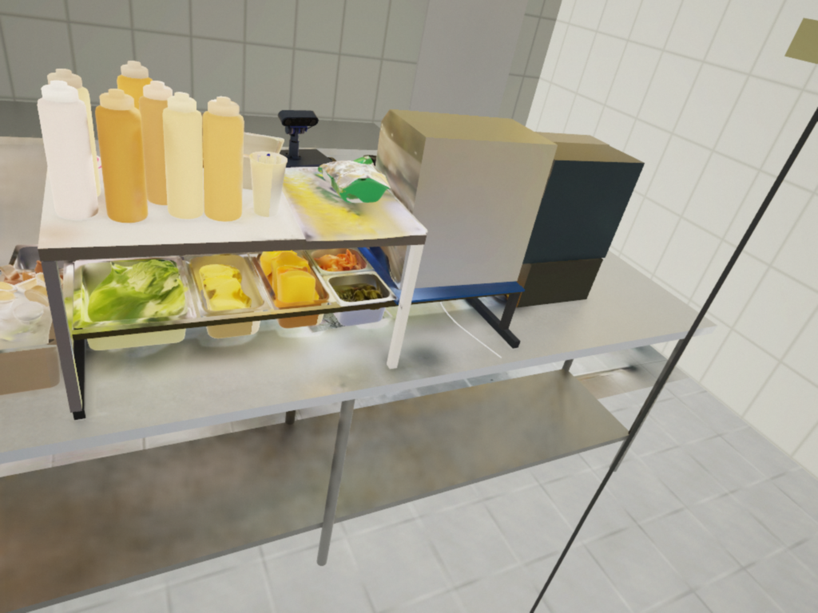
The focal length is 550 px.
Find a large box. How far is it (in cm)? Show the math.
Location: (478, 199)
Edge pixels: (456, 285), (469, 115)
Span in the image = √((469 - 456)² + (285 - 115)²) = 170 px
True span ≈ 52.4 cm
Distance = focal length · true span / span in the image = 550 · 52.4 / 170 = 169.5 cm
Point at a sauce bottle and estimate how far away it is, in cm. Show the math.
Location: (219, 187)
Edge pixels: (223, 116), (223, 221)
Span in the image = 221 - 116 = 105 px
True span ≈ 24.5 cm
Distance = focal length · true span / span in the image = 550 · 24.5 / 105 = 128.3 cm
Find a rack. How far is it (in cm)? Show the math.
Location: (192, 235)
Edge pixels: (48, 295), (425, 234)
Span in the image = √((425 - 48)² + (295 - 234)²) = 382 px
True span ≈ 87.4 cm
Distance = focal length · true span / span in the image = 550 · 87.4 / 382 = 125.8 cm
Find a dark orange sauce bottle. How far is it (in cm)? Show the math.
Location: (121, 204)
Edge pixels: (117, 110), (126, 222)
Span in the image = √((126 - 117)² + (222 - 110)²) = 112 px
True span ≈ 24.1 cm
Distance = focal length · true span / span in the image = 550 · 24.1 / 112 = 118.3 cm
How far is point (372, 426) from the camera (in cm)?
245.6
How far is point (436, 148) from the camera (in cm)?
148.1
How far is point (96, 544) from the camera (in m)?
1.789
